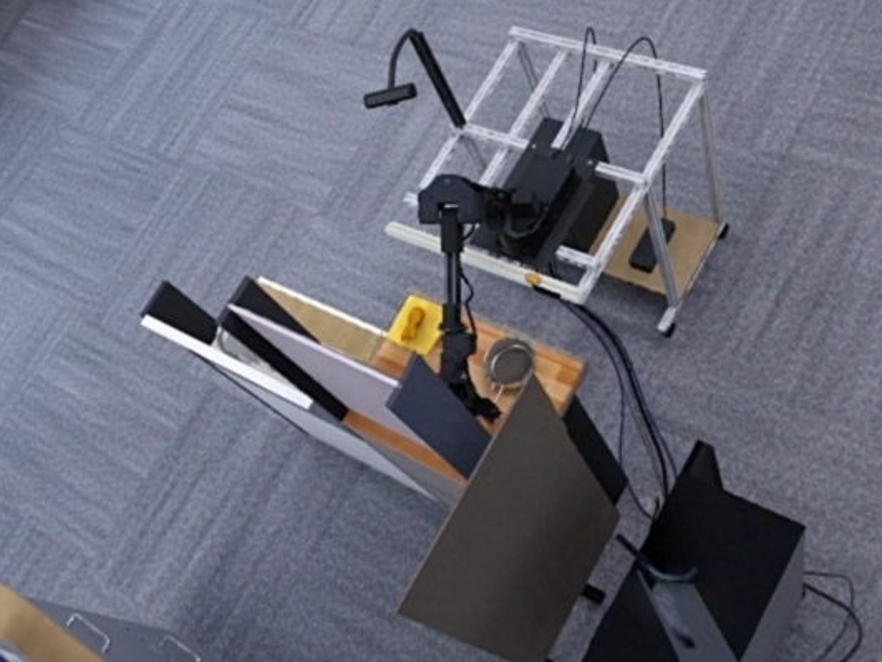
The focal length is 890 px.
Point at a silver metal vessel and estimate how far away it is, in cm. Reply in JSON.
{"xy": [509, 372], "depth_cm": 163.9}
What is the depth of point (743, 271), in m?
2.236
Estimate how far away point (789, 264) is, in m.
2.205
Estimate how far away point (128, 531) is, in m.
2.509
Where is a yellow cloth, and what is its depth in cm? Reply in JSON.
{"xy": [423, 342], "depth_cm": 171.4}
